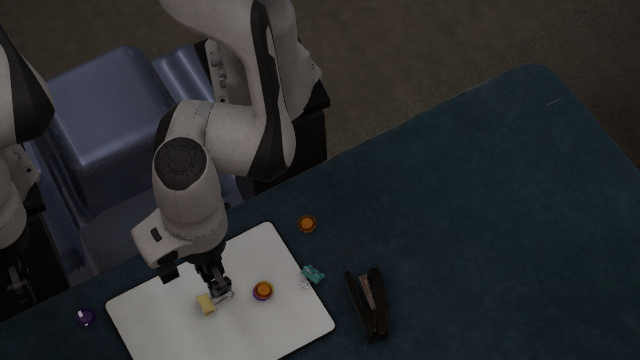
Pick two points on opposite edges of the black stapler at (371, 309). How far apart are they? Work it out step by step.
True size ≈ 10.9 cm
Edge pixels: (362, 275), (380, 340)
Size in pixels = √((380 − 362)² + (340 − 275)²) = 67 px
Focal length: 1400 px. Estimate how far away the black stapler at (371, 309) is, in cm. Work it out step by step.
Depth = focal length × true size ÷ size in pixels = 1400 × 10.9 ÷ 67 = 227.8 cm
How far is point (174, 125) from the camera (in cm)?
186.8
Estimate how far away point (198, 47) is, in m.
2.41
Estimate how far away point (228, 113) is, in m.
1.88
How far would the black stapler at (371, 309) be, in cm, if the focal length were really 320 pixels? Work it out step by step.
Depth = focal length × true size ÷ size in pixels = 320 × 10.9 ÷ 67 = 52.1 cm
